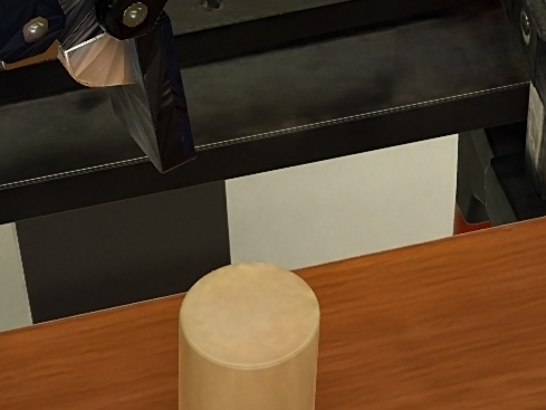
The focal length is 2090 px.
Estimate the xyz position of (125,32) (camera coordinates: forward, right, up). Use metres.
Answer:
(0.357, -0.025, 0.029)

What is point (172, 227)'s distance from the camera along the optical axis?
2.564ft

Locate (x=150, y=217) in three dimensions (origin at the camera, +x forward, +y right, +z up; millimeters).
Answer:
(775, -45, -5)

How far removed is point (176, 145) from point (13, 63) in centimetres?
4.7

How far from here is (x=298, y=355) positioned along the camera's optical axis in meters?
0.457

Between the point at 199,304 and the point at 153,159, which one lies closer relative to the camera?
the point at 153,159

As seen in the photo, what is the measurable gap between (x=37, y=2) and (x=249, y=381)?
5.46 inches

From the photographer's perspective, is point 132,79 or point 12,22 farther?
point 132,79

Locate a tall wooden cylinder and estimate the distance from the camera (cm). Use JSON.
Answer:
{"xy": [260, 345], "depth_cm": 45.8}

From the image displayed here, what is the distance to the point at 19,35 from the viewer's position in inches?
13.56

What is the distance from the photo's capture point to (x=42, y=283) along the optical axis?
786mm

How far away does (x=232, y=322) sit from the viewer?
46.3 centimetres

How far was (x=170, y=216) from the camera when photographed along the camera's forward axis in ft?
2.549

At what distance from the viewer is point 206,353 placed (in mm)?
457

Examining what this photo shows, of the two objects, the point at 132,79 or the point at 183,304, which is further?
the point at 183,304

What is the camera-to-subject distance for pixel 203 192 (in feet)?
2.534

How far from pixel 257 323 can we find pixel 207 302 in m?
0.013

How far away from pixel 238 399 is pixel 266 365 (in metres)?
0.011
